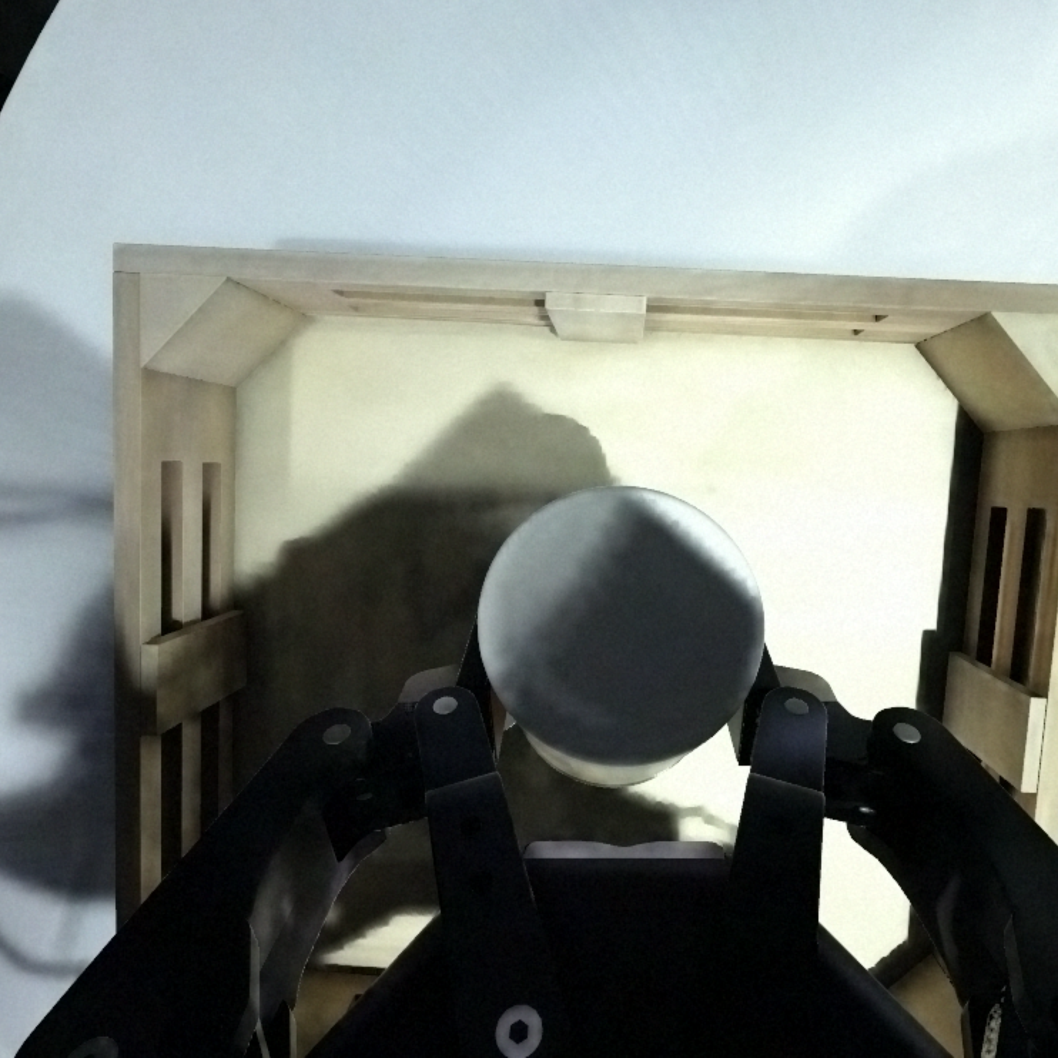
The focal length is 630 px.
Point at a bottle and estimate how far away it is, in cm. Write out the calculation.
Pixel: (616, 622)
Opposite edges: (534, 512), (706, 741)
Size in the image = √((706 - 534)² + (741 - 512)²) = 286 px
Real size ≈ 5.4 cm
Depth = focal length × real size / size in the image = 630 × 5.4 / 286 = 11.9 cm
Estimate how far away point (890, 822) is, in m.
0.12
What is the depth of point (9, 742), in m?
0.26
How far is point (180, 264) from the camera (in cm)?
19.0
